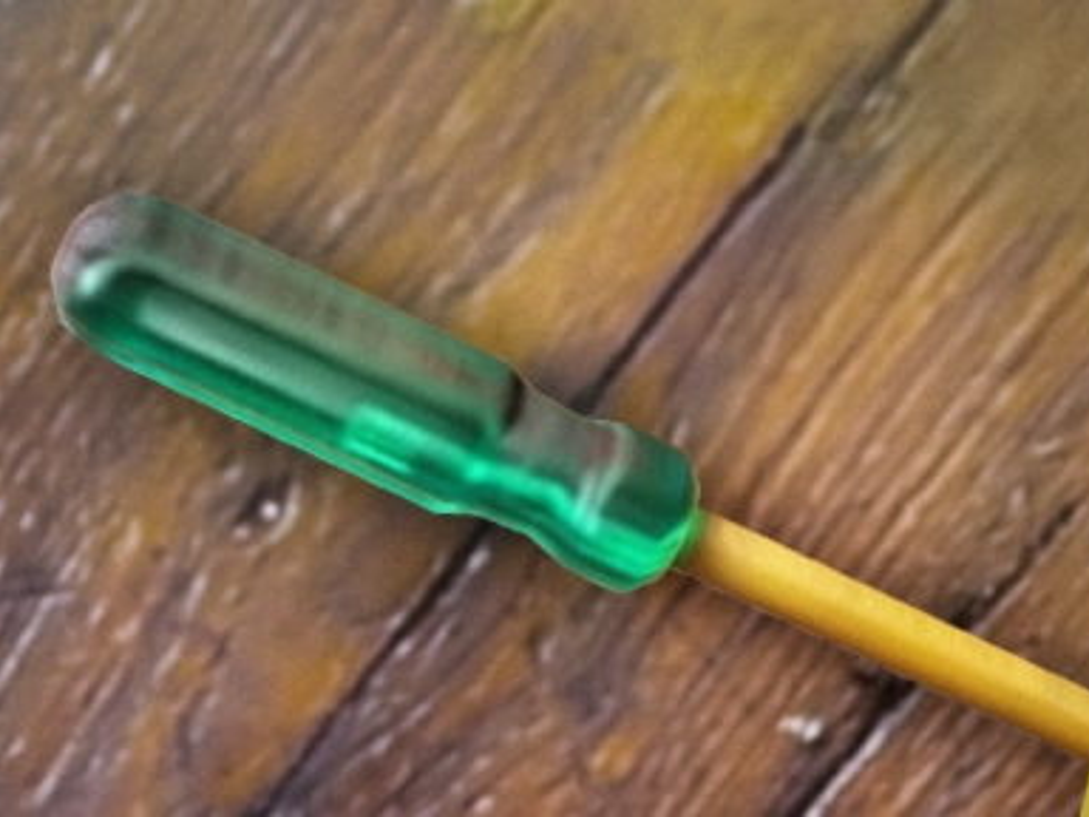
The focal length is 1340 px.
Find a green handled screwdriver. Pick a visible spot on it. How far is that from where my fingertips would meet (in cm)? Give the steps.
Where the fingertips would meet: pixel (533, 774), depth ~ 10.7 cm
Green handled screwdriver: pixel (500, 466), depth ~ 14.1 cm
Ahead = object depth - fingertip depth = 14.1 - 10.7 = 3.4 cm
Right of the fingertips ~ -0.3 cm
Down from the fingertips ~ -2.3 cm
Straight-line distance = sqrt(ahead**2 + right**2 + down**2) = sqrt(3.4**2 + (-0.3)**2 + (-2.3)**2) = 4.1 cm
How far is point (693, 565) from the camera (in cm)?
14.7
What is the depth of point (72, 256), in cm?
13.9
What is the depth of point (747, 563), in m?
0.15
